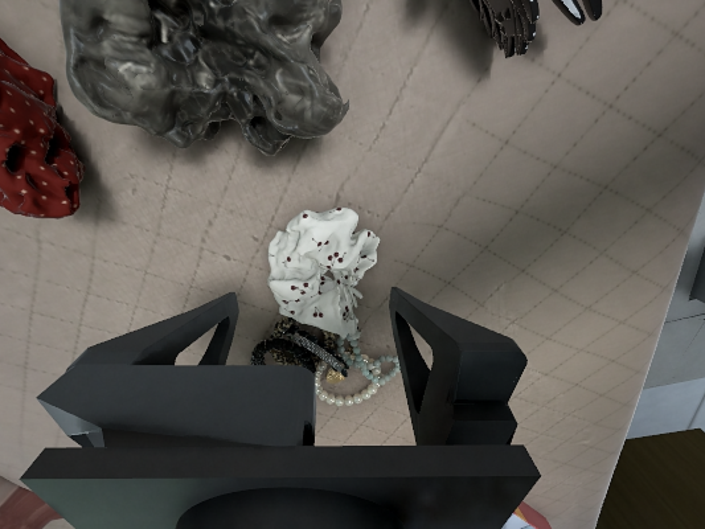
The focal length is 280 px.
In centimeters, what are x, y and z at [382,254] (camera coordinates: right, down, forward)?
(2.0, -0.7, 20.3)

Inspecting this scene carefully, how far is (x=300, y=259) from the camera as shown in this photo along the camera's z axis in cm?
17.7

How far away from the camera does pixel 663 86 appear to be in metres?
0.163

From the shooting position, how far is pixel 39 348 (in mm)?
218

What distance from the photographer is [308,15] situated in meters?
0.105

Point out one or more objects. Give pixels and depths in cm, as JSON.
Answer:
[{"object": "red scrunchie", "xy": [32, 163], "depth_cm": 11.5}, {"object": "black hair tie", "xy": [257, 353], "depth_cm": 22.5}, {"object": "white pearl bracelet", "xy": [341, 401], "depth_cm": 27.0}, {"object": "pale blue-green bead bracelet", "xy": [357, 365], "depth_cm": 23.5}, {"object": "white cherry print scrunchie", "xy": [303, 275], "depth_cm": 18.5}]

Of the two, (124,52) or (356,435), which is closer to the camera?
(124,52)

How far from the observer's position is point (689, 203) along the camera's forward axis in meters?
0.199

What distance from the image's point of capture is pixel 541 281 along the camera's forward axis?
219 mm

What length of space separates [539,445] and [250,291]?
0.349m

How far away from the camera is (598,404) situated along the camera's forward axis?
29.5 centimetres

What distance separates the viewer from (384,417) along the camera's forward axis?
0.974 ft

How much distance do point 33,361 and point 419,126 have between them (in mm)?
362

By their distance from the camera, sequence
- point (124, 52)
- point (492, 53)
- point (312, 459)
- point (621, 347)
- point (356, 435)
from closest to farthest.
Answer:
point (312, 459) → point (124, 52) → point (492, 53) → point (621, 347) → point (356, 435)

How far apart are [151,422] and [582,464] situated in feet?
1.536

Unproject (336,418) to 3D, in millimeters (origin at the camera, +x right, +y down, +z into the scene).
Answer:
(-19, 161, 295)

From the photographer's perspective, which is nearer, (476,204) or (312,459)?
(312,459)

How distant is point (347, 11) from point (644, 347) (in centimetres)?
33.8
